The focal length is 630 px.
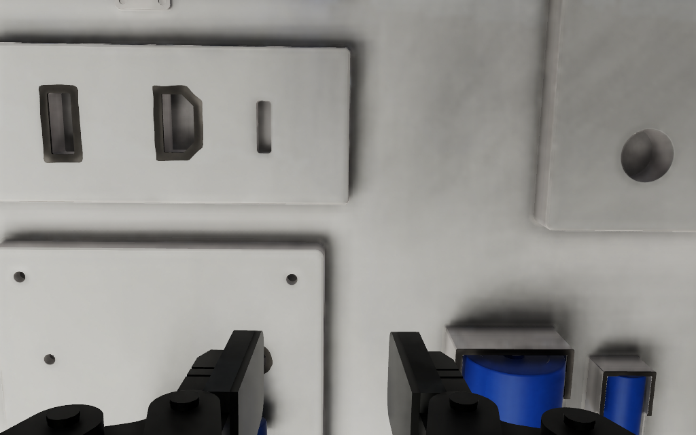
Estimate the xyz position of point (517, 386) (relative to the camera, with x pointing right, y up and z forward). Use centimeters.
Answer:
(5.2, -5.2, 19.3)

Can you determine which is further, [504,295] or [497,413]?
[504,295]

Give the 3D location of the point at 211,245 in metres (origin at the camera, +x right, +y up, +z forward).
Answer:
(-0.046, -0.009, 0.212)

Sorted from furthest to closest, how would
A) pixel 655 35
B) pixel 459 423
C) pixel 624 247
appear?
pixel 624 247 → pixel 655 35 → pixel 459 423

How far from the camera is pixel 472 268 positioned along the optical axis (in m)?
0.220

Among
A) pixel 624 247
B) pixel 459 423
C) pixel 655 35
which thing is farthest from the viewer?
pixel 624 247

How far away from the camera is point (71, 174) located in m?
0.202

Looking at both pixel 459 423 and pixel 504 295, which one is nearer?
pixel 459 423

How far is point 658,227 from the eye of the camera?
204 millimetres

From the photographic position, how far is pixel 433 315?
8.77 inches

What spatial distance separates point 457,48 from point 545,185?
0.175 ft

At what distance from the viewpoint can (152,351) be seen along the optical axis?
0.214 meters

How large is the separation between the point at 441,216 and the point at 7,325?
0.152 m

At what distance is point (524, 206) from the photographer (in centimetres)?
21.6

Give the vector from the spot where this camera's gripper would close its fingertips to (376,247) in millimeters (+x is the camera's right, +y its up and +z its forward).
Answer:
(15, 28, 70)

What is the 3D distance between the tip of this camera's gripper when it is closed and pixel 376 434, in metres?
0.095

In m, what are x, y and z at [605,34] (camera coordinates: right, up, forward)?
(0.079, 0.056, 0.192)

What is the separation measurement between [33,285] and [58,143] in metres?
0.048

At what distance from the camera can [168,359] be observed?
0.215 meters

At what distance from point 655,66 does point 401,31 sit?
80 mm

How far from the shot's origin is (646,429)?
23.3 centimetres

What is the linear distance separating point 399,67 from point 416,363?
0.361ft

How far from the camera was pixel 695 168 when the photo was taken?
0.658 feet

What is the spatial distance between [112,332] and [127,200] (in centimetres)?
4.6

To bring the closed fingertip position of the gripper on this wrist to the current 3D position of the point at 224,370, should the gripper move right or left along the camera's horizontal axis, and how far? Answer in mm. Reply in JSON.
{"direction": "left", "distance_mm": 19}

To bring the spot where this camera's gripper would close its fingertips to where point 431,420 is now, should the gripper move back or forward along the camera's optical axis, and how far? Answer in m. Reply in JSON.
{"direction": "back", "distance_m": 0.044}

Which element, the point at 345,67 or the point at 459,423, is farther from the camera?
the point at 345,67
